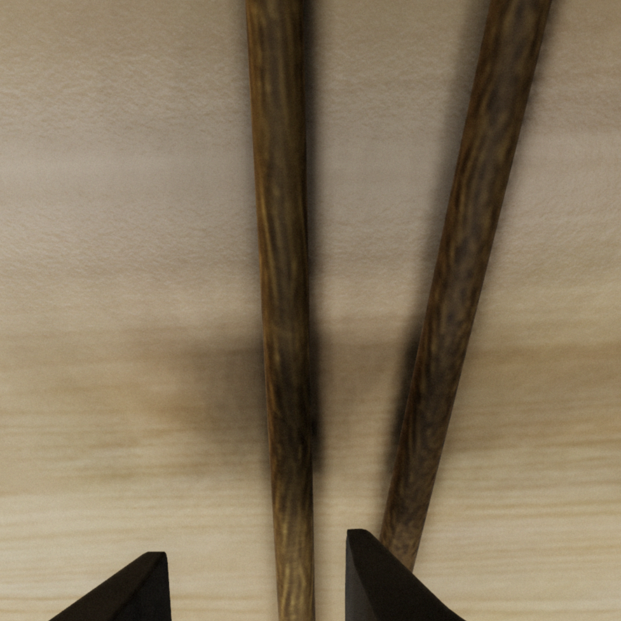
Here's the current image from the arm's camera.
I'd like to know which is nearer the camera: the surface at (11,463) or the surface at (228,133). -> the surface at (228,133)
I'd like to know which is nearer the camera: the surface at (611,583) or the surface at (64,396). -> the surface at (64,396)
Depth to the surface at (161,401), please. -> 0.106 m
